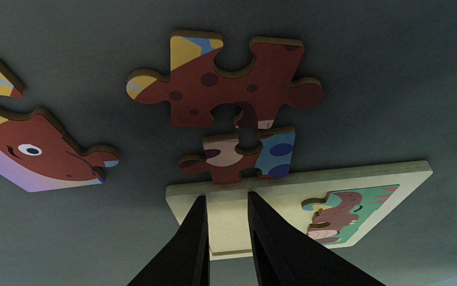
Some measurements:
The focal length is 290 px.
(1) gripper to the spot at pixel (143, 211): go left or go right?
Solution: Left.
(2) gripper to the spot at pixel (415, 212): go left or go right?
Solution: Right.
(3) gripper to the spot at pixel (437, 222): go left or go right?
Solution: Right.
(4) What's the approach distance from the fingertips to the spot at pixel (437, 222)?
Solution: Approximately 4.1 centimetres.
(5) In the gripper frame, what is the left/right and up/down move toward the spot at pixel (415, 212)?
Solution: Right by 11.6 centimetres, down by 4.2 centimetres.
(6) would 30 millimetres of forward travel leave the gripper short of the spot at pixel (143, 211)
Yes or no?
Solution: No.
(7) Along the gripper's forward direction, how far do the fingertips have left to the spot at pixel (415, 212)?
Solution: Approximately 3.1 centimetres.
